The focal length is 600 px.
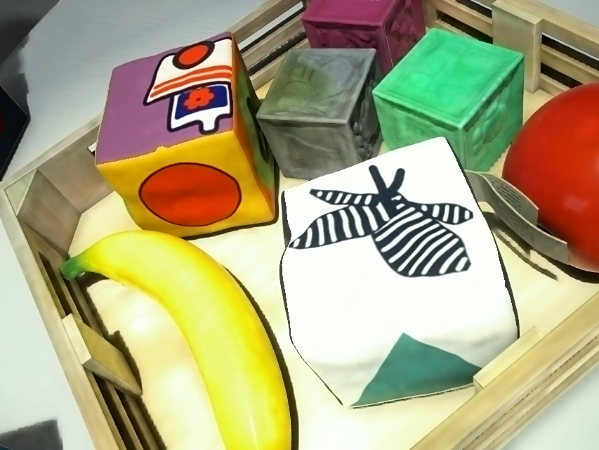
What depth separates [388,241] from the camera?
222 millimetres

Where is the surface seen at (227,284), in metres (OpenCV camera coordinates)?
(-0.035, 0.029, 0.293)

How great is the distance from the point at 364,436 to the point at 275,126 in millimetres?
165

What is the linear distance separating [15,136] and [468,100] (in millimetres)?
351

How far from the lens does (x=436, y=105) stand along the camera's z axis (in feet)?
0.96

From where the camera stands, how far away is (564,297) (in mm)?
274

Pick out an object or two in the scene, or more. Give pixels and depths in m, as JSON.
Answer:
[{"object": "banana", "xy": [240, 401], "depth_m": 0.254}, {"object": "white cube", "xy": [382, 280], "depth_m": 0.211}]

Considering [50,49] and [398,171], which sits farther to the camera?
[50,49]

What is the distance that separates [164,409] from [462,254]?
173 millimetres

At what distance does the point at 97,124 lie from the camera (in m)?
0.36

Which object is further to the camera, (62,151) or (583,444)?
(62,151)

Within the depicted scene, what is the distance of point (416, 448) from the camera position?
207 mm

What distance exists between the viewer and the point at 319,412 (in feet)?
0.90

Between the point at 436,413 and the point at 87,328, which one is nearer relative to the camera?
the point at 436,413

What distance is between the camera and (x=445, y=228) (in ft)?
0.71

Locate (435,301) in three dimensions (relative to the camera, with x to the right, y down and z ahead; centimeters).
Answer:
(4.5, 2.6, 20.2)

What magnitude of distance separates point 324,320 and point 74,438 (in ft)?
0.58

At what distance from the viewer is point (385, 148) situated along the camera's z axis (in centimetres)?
35.4
